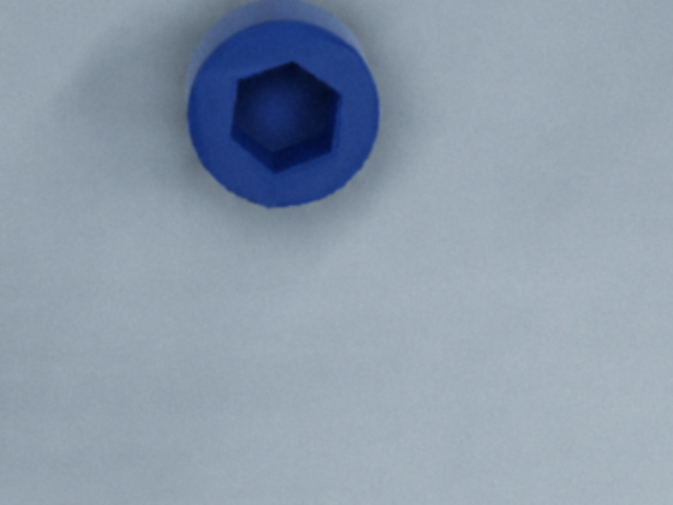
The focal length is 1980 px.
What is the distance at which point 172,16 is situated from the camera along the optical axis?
0.144 meters

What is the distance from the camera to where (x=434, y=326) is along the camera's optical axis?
0.503 ft

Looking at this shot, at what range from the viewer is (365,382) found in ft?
0.506

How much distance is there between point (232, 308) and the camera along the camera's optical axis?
15.1cm

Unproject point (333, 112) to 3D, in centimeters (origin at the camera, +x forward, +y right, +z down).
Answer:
(13.3, 0.0, -0.9)

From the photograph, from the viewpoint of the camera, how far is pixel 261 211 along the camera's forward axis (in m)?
0.149

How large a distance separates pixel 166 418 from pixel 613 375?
35mm

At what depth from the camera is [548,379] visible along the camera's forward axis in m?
0.156

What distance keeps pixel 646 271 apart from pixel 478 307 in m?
0.013

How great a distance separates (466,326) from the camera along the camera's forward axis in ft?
0.504

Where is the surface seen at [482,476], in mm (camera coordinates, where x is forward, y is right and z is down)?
(158, 11, 18)

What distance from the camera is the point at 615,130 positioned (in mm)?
150

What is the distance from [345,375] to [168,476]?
0.053 ft

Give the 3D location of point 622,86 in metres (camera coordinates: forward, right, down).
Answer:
(0.149, 0.021, -0.012)

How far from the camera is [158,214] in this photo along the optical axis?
0.149 m

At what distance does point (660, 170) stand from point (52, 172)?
0.045m
